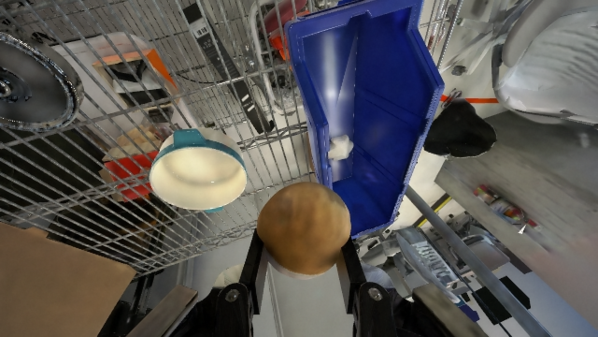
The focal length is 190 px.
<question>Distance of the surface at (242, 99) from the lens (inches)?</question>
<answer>29.1 in</answer>
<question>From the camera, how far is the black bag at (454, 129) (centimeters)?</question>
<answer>138.6 cm</answer>
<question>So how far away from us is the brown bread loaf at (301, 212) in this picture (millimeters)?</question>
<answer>89 mm</answer>
